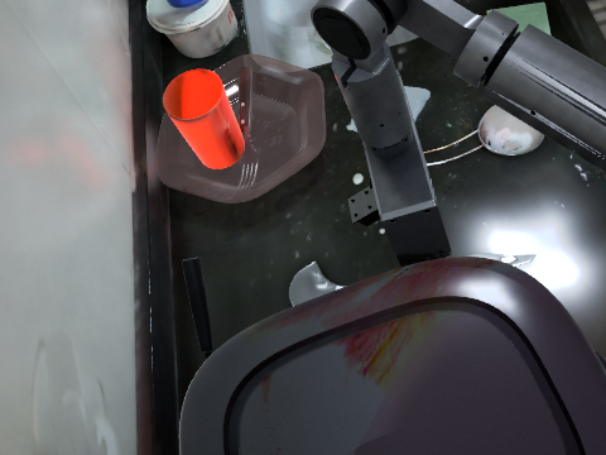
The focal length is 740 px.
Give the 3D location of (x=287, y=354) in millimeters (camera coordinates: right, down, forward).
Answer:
(-11, 85, 495)

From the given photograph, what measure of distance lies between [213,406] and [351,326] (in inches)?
4.12

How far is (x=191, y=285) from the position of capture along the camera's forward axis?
0.61 metres

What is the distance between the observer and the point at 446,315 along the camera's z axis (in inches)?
18.80

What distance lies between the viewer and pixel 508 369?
0.45 m

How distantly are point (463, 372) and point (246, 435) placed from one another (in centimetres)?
14.1

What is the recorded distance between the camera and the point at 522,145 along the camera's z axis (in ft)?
2.80

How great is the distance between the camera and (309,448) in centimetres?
45.2

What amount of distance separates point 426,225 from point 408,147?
0.06 meters

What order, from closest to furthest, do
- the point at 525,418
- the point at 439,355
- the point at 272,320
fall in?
the point at 525,418, the point at 439,355, the point at 272,320

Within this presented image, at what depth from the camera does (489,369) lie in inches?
17.86

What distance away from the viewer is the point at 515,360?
45.3 cm

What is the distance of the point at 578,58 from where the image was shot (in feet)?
1.50

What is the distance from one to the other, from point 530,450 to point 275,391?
0.514 ft

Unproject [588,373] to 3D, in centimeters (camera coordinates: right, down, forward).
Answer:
(16.9, 8.6, 44.5)

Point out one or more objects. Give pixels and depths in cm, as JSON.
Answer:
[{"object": "white tub", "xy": [203, 39], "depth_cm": 102.4}, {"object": "orange cup", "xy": [207, 135], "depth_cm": 87.0}, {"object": "round metal utensil", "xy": [501, 135], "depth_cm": 85.3}]

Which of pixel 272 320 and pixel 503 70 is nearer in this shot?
pixel 503 70

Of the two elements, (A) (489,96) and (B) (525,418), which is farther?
(A) (489,96)
